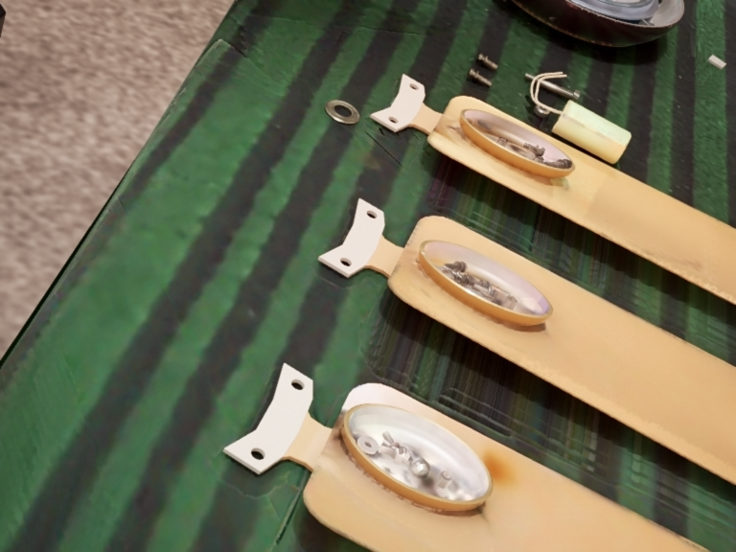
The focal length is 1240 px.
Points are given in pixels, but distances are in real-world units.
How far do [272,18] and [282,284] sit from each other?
0.936 ft

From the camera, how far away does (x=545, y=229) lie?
83.9 cm

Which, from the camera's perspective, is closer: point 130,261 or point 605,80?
point 130,261

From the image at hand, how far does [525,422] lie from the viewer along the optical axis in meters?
0.689

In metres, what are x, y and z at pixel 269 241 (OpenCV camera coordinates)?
(-0.057, -0.020, 0.719)

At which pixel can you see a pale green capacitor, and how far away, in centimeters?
(584, 131), 92.1 centimeters

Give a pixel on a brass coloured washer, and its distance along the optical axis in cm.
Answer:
(348, 107), 85.1 cm

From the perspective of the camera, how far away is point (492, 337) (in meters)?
0.704

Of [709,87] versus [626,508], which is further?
[709,87]

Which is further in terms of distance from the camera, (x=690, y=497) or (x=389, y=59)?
(x=389, y=59)

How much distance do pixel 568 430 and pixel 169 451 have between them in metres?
0.237

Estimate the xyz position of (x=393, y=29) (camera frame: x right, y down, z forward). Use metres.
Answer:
(0.020, -0.192, 0.964)

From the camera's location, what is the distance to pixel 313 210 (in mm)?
757

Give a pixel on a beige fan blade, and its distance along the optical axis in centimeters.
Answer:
(675, 376), 76.7 centimeters

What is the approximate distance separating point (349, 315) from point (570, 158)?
0.290 metres

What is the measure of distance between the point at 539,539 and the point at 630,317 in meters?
0.218

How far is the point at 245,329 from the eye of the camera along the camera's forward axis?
65.9cm

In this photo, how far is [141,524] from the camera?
1.788ft

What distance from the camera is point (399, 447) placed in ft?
2.028

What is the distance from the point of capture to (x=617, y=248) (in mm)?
855
